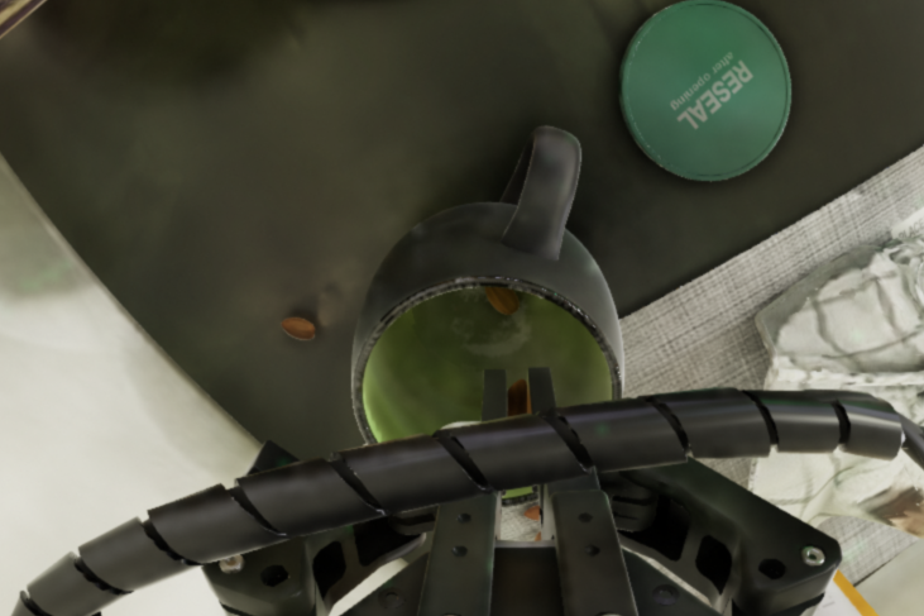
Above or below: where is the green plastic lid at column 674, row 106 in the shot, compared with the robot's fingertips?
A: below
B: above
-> B
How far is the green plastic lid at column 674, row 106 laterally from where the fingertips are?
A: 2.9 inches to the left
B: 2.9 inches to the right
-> B
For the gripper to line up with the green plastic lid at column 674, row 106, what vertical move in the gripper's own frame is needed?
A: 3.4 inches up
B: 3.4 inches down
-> A
